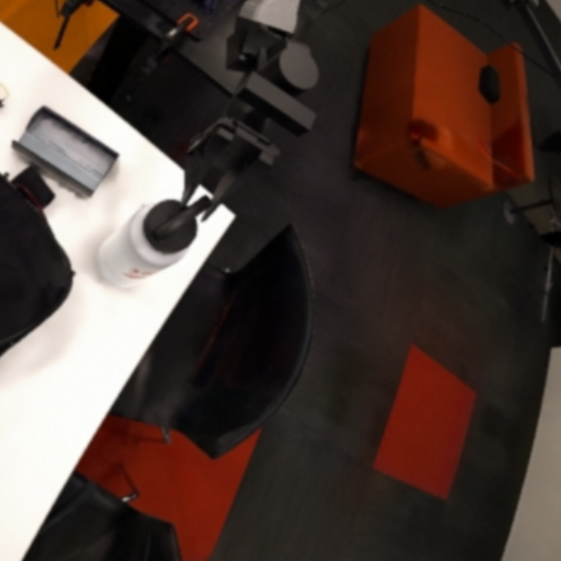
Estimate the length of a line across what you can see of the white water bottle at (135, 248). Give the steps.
Real size ≈ 8.4 cm
Opposite edges: (119, 227), (155, 273)
Apparent size = √((155 - 119)² + (273 - 227)²) = 58 px
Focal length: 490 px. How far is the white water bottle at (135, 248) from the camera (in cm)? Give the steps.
Depth = focal length × real size / apparent size = 490 × 8.4 / 58 = 71.0 cm
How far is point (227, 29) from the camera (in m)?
0.845
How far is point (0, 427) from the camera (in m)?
0.688
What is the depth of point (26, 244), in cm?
60.2
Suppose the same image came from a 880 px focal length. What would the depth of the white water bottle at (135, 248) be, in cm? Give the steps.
Depth = focal length × real size / apparent size = 880 × 8.4 / 58 = 127.4 cm
